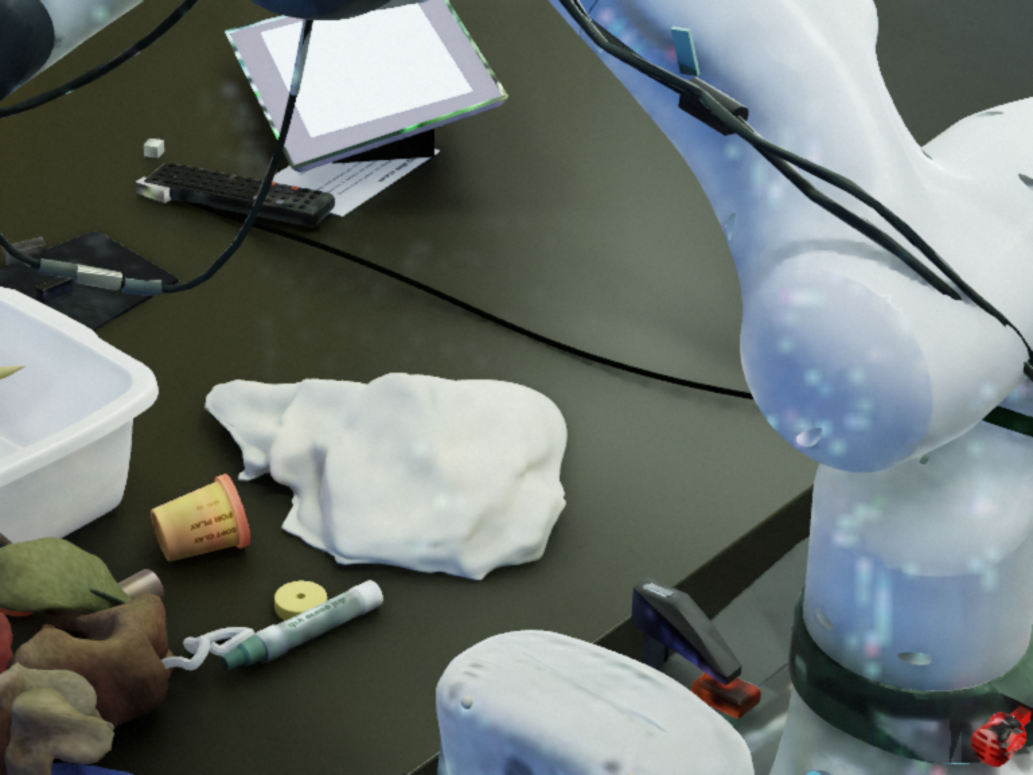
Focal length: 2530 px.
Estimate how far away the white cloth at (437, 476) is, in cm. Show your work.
True size ~ 23.1 cm
Edge pixels: (243, 461), (562, 486)
Size in the image = sqrt((562 - 243)**2 + (486 - 461)**2) = 320 px
Distance from the camera = focal length * true size / size in the image = 2530 * 23.1 / 320 = 182.6 cm
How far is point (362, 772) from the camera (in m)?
1.565
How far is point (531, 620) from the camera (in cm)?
169.9
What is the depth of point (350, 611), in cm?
168.4
